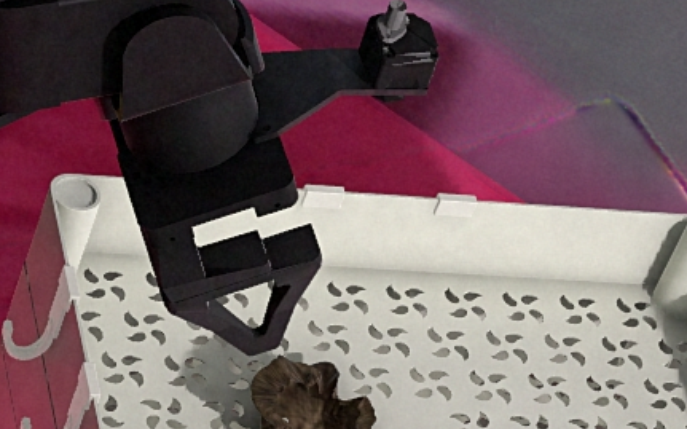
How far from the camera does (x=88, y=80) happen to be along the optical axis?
1.39 metres

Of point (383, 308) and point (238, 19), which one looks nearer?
point (238, 19)

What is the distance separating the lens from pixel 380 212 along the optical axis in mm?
1731

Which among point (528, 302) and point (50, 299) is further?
point (528, 302)

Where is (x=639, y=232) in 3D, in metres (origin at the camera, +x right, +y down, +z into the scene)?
(0.148, 0.009, 1.780)

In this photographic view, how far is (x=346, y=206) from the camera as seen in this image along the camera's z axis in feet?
5.65

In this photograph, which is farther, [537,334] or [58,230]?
[537,334]

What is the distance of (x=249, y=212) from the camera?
5.617 feet

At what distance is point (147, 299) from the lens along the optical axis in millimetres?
1698

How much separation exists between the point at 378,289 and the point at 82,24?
41.2 centimetres

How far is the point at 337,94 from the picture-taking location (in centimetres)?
146.1

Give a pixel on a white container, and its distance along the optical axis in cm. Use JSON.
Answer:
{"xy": [579, 244], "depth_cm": 177.7}

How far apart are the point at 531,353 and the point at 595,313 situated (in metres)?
0.05

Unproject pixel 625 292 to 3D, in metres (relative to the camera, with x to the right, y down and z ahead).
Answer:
(0.143, 0.040, 1.801)

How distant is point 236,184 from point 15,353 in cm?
23.9

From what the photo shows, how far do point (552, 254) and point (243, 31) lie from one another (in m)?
0.39

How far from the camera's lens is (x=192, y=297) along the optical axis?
144.3 cm

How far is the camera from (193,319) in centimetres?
146.3
